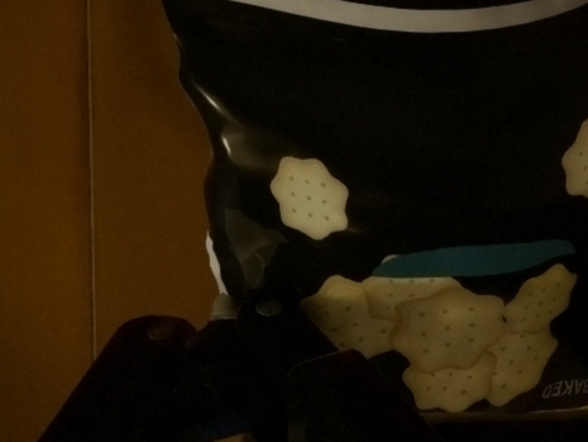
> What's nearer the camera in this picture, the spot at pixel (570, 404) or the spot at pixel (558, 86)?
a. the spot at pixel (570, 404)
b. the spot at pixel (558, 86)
b
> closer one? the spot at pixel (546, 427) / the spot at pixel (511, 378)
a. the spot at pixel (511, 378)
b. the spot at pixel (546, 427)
b
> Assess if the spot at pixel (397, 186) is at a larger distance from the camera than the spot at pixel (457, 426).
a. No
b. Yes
b
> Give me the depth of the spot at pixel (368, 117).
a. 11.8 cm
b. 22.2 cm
a
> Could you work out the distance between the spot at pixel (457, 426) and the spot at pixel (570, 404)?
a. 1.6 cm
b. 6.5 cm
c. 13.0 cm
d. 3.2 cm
b
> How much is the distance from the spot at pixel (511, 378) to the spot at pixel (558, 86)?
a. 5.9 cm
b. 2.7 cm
a
